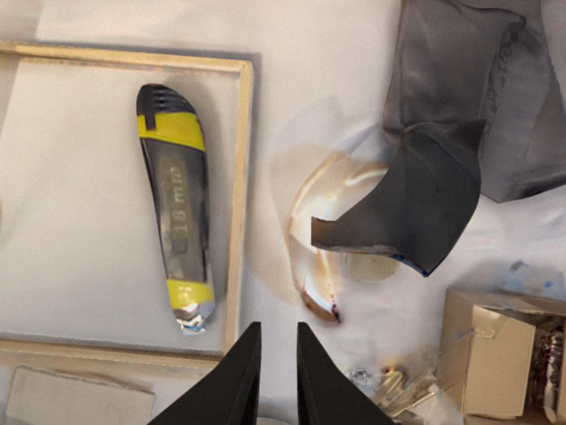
depth to the point at (219, 296):
217 mm.
the grey cloth located at (452, 68) / the point at (63, 178) distance:
269 mm.
depth reading for the grey cloth located at (452, 68):
205 mm.
camera-to-point at (211, 102) distance:
217 mm.
the point at (63, 178) depth estimate:
218 mm.
